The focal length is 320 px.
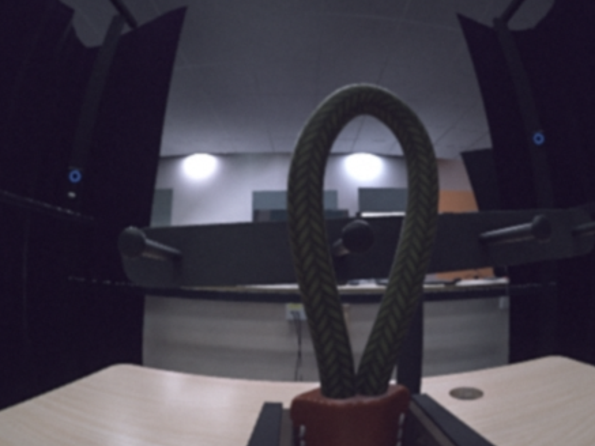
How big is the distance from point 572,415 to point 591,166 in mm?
1376

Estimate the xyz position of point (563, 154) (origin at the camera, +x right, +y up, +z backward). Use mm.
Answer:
(1374, 366, -1207)

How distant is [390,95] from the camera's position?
0.209ft

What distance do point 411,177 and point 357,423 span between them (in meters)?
0.051

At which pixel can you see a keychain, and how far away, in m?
(336, 429), 0.050 m

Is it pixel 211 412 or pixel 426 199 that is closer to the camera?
pixel 426 199

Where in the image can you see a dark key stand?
(219, 253)

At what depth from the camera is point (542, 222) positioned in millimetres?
83

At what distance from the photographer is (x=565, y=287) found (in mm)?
1145

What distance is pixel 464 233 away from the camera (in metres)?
0.125

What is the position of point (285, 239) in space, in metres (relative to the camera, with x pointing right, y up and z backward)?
(-0.005, -0.007, -0.124)

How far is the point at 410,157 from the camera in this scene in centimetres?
6.4

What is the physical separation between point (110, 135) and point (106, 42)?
0.552 metres

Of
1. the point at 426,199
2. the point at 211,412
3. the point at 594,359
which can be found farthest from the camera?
the point at 594,359

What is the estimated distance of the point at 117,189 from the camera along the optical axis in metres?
1.301

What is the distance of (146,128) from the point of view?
1.292 metres

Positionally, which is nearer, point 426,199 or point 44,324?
point 426,199

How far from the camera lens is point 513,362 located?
1086mm

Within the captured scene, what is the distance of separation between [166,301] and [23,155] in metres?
1.066
